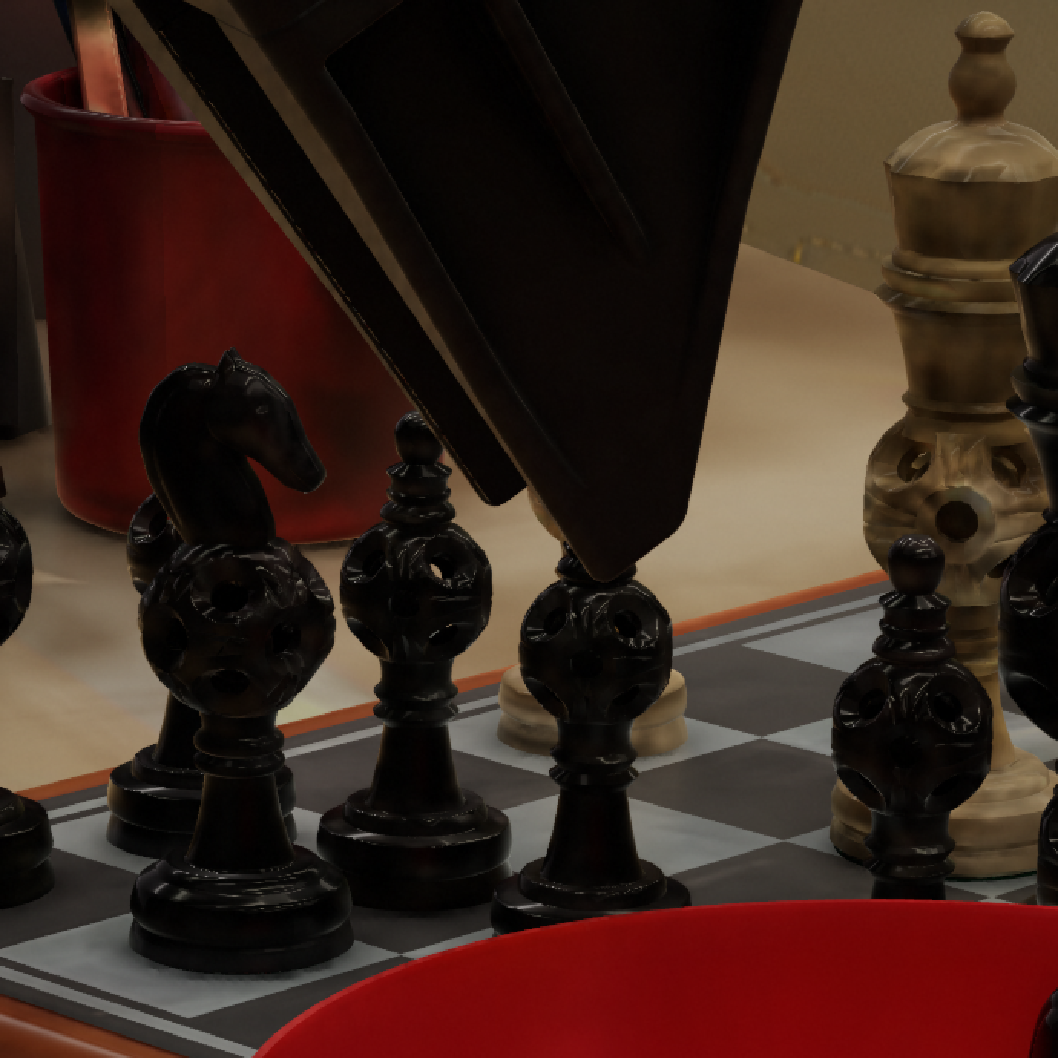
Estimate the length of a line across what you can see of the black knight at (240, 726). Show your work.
Physical span: about 8.4 cm
Endpoints: (240, 355), (240, 974)
Span in pixels = 974 - 355 = 619 px
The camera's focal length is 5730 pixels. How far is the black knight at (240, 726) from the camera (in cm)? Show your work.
Depth = focal length * physical span / span in pixels = 5730 * 8.4 / 619 = 77.8 cm
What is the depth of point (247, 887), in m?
0.78
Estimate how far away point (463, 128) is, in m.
0.61
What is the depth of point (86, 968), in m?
0.78
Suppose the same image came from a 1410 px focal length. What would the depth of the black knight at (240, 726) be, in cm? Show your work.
Depth = focal length * physical span / span in pixels = 1410 * 8.4 / 619 = 19.1 cm
